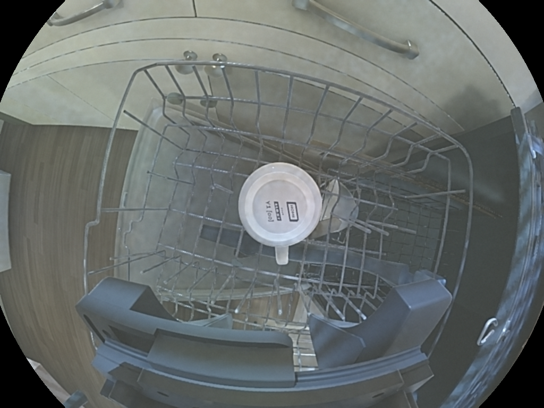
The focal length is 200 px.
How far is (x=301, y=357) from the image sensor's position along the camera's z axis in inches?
24.00

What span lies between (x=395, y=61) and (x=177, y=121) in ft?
1.273

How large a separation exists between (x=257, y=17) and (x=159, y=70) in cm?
22.6

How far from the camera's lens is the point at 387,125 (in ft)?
1.086

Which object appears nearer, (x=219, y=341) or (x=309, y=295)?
(x=219, y=341)

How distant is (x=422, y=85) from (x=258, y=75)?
24.9 cm

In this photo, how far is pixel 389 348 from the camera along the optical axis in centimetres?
4.3

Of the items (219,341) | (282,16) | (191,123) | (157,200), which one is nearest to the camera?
(219,341)

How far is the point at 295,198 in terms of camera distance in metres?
0.194

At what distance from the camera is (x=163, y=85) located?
0.324m

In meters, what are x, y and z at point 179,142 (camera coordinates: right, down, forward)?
(-0.188, -0.126, 0.365)

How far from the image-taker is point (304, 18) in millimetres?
147

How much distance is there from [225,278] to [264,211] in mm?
358

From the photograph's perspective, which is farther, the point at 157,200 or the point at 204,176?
the point at 204,176

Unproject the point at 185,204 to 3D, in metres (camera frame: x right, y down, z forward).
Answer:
(-0.184, 0.001, 0.396)

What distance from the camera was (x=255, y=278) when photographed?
10.36 inches

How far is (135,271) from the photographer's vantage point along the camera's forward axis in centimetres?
32.3

